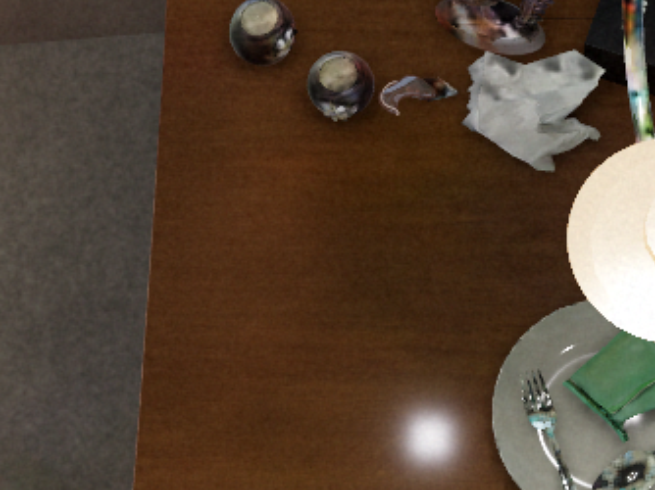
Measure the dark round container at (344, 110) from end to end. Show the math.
Physical size ≈ 6.4 cm
Opposite edges: (316, 60), (364, 108)
Size in pixels = sqrt((364 - 316)^2 + (108 - 60)^2) = 68 px
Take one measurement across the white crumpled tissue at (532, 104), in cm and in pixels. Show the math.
Physical size ≈ 9.8 cm
Opposite edges: (529, 162), (535, 60)
Size in pixels = sqrt((535 - 529)^2 + (162 - 60)^2) = 102 px
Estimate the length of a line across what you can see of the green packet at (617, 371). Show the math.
Physical size ≈ 7.4 cm
Opposite edges: (599, 351), (650, 409)
Size in pixels = sqrt((650 - 599)^2 + (409 - 351)^2) = 77 px
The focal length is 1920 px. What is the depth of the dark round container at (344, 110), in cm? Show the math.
Distance = focal length * physical size / size in pixels = 1920 * 6.4 / 68 = 180.7 cm
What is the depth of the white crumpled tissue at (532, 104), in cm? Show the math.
Distance = focal length * physical size / size in pixels = 1920 * 9.8 / 102 = 184.5 cm
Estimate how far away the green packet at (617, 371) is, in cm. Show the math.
Distance = focal length * physical size / size in pixels = 1920 * 7.4 / 77 = 184.5 cm
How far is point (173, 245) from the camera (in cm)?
183.1
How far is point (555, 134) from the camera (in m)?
1.845
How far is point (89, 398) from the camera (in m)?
2.613
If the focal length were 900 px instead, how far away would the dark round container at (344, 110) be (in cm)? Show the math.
Distance = focal length * physical size / size in pixels = 900 * 6.4 / 68 = 84.7 cm
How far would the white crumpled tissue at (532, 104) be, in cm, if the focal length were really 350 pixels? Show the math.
Distance = focal length * physical size / size in pixels = 350 * 9.8 / 102 = 33.6 cm
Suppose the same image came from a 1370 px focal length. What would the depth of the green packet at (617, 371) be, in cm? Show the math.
Distance = focal length * physical size / size in pixels = 1370 * 7.4 / 77 = 131.7 cm
